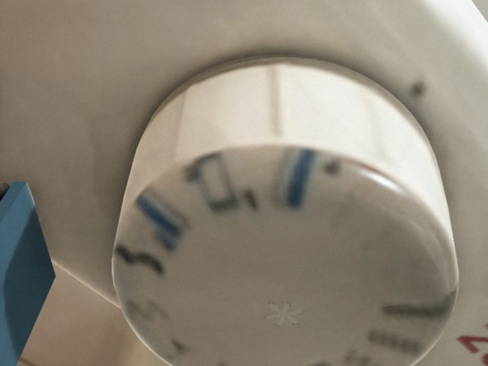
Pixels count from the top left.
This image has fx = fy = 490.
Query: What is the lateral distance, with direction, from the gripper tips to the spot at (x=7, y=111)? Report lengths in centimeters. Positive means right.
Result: -5
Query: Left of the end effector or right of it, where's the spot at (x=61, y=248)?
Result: left
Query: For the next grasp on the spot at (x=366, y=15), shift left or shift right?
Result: right
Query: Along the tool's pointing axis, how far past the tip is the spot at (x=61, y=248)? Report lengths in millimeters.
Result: 16
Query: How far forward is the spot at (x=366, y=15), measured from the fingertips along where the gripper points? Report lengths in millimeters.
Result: 13
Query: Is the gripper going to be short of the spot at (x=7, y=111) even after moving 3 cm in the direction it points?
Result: No.
